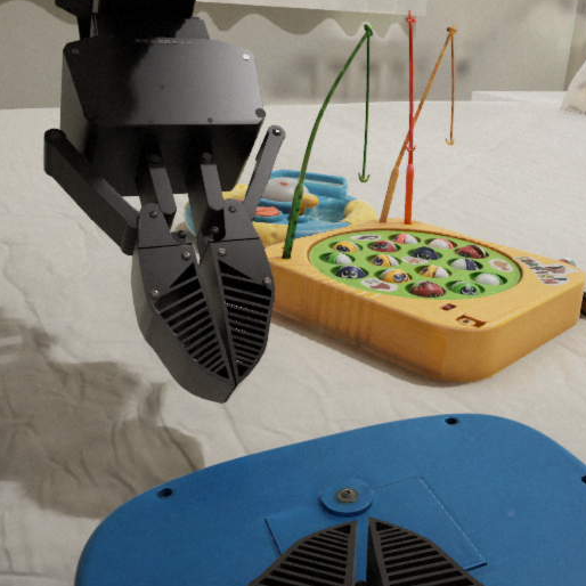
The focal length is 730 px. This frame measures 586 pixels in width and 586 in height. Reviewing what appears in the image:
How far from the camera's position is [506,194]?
78.5 cm

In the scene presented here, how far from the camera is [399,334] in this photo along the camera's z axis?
0.390 meters

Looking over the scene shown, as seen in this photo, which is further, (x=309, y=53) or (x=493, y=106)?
(x=309, y=53)

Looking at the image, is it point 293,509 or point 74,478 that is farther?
point 74,478

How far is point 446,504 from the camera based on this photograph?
9.35 inches

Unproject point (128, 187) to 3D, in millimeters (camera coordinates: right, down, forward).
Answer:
(-74, -48, 337)

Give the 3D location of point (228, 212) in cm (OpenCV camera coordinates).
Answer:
(-2.7, -3.4, 30.8)

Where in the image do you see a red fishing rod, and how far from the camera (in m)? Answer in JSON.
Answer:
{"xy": [408, 213], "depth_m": 0.543}

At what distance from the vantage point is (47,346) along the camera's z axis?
425 mm

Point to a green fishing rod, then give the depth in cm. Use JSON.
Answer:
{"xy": [298, 195], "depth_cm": 44.3}

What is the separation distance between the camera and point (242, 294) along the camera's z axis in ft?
0.968

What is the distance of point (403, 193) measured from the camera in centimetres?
76.9

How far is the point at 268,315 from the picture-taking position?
29.3 cm

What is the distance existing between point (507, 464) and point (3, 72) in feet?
5.419

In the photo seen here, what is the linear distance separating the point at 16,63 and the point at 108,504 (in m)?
1.570

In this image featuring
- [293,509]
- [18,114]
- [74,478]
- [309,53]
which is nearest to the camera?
[293,509]

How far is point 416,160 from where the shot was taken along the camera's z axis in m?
0.942

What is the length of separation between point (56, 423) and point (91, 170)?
0.126 m

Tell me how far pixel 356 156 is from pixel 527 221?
1.036 feet
